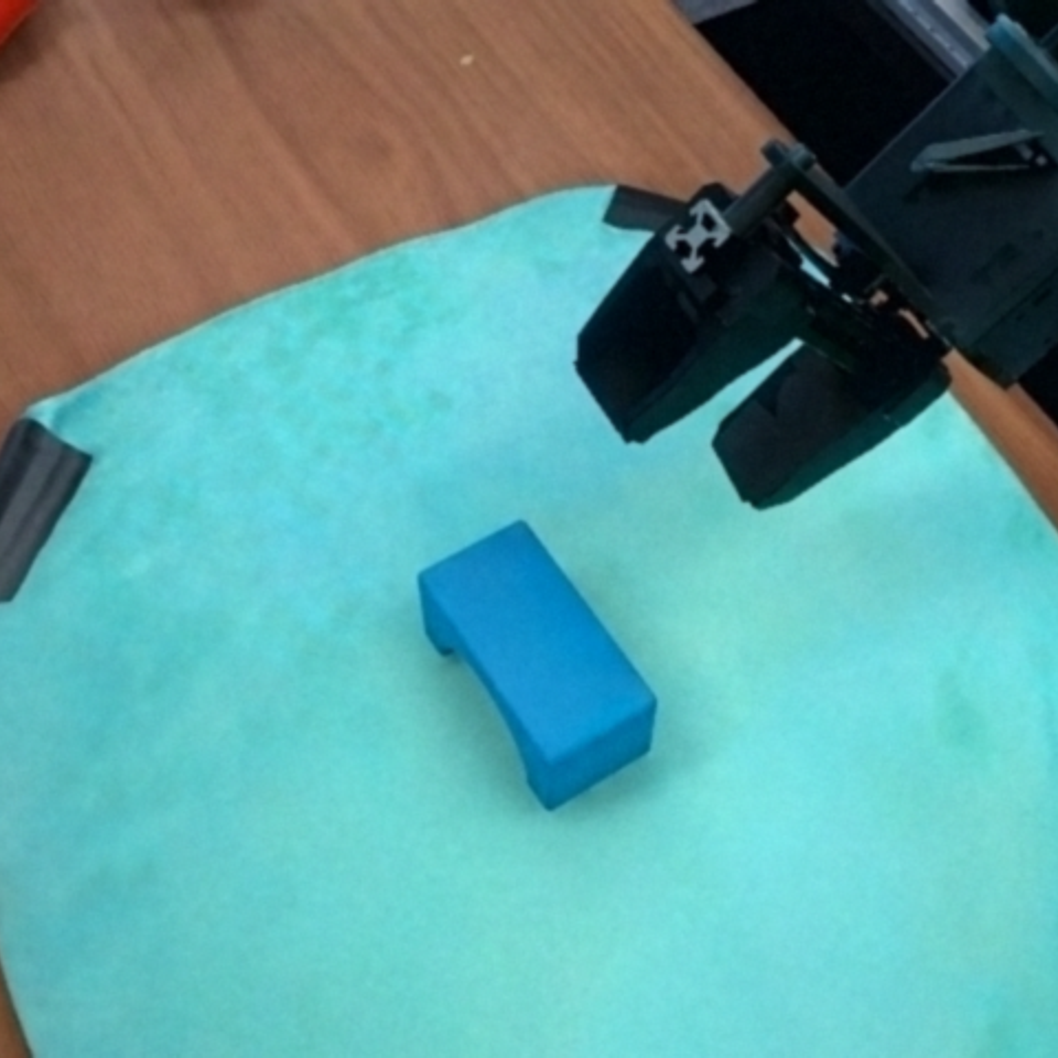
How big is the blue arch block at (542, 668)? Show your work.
Physical size ≈ 6.4 cm
Edge pixels: (461, 548), (614, 773)
Size in pixels = √((614 - 461)² + (773 - 548)²) = 272 px
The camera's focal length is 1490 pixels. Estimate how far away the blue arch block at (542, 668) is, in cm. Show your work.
Distance = focal length · physical size / size in pixels = 1490 · 6.4 / 272 = 35.1 cm
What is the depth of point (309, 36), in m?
0.496
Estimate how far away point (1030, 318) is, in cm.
28.2
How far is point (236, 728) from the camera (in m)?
0.359
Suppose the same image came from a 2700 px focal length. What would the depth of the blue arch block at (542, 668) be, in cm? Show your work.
Distance = focal length · physical size / size in pixels = 2700 · 6.4 / 272 = 63.5 cm
